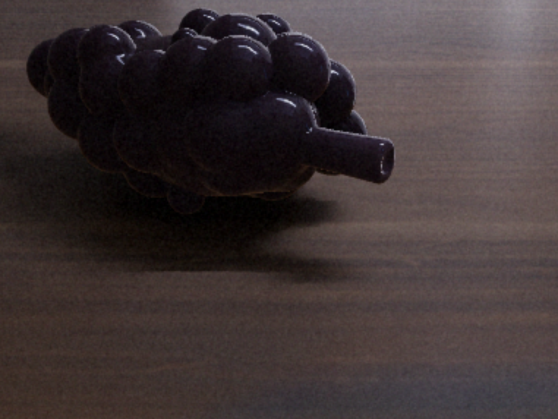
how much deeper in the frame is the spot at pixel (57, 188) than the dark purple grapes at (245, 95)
5.7 cm
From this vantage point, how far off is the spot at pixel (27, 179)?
32.5 cm
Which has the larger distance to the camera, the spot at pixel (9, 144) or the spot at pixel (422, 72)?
the spot at pixel (422, 72)
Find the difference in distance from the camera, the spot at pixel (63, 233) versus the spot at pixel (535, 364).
6.5 cm
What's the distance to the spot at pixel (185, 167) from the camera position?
27.6 cm
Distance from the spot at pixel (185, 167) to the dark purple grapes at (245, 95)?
3.0 cm
